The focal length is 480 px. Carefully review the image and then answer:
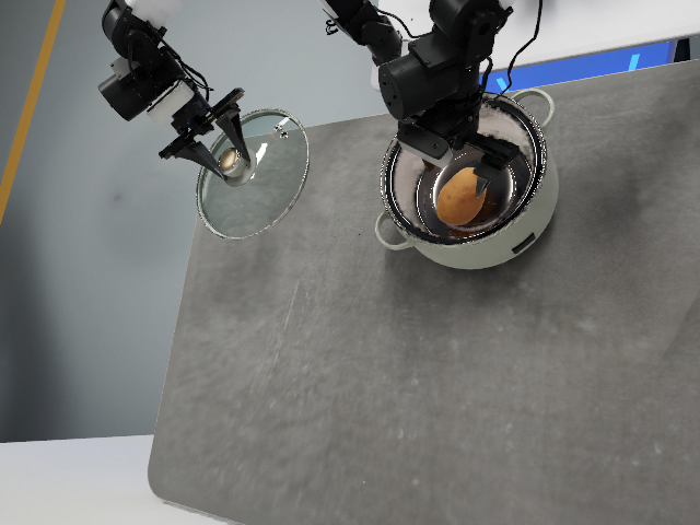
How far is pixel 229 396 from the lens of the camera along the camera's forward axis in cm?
92.5

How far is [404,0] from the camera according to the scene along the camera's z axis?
3.180 feet

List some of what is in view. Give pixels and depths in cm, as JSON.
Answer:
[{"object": "clear glass lid", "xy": [272, 178], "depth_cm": 75.0}]

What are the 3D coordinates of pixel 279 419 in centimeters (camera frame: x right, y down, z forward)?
(-12.6, 28.1, 86.1)

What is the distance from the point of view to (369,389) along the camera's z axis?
2.620ft

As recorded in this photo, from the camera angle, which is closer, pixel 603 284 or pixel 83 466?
pixel 603 284

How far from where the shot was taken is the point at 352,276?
0.87m

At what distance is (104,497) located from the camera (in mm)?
938

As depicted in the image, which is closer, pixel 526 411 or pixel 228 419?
pixel 526 411

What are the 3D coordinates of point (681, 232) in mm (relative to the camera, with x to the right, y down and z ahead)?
(450, -41, 653)

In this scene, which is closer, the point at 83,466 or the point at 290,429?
the point at 290,429

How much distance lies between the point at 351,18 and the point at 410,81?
38.8 centimetres

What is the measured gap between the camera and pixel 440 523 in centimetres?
69.6

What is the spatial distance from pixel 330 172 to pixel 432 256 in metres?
0.32

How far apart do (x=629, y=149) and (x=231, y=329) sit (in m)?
0.76

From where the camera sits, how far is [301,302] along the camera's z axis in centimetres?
90.6

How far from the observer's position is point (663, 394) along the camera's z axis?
0.62 meters

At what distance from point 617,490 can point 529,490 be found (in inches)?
4.19
